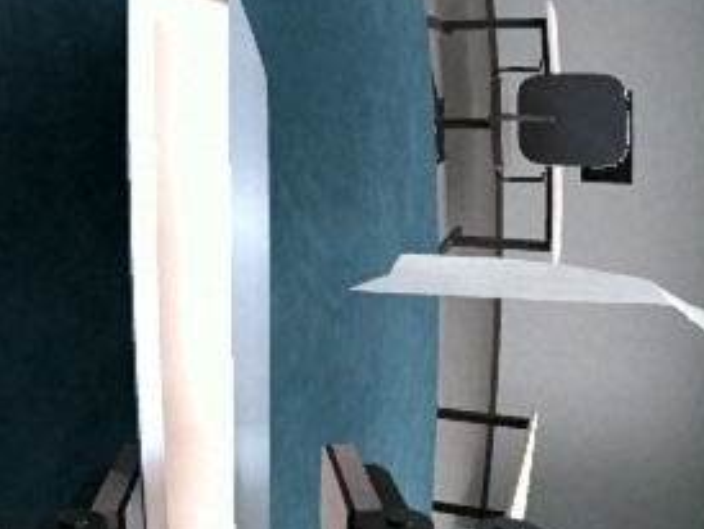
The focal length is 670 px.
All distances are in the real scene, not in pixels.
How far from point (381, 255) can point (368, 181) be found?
6.5 centimetres

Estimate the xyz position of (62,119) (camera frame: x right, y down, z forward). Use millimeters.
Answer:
(-90, -48, 195)

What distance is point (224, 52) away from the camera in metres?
0.135

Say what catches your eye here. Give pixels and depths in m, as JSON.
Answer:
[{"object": "white rectangular sheet", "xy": [525, 276], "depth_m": 0.370}, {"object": "metal tray", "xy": [206, 157], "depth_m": 0.134}]

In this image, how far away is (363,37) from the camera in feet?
1.526

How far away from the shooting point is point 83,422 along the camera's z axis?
0.208 meters

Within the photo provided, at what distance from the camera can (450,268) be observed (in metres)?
0.390

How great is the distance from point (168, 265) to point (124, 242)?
0.106 meters

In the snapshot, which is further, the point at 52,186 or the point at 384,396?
the point at 384,396

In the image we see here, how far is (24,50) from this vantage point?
177mm

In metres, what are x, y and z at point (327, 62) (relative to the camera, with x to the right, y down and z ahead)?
(-0.012, -0.125, 0.402)

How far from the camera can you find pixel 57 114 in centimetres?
19.3

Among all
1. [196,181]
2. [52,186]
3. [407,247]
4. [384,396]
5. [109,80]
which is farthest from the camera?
[407,247]

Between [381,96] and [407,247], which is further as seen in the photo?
[407,247]

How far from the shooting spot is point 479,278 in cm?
37.3

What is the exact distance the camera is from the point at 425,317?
667 millimetres

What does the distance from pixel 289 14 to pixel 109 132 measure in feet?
0.552

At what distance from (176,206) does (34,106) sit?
8.7 centimetres
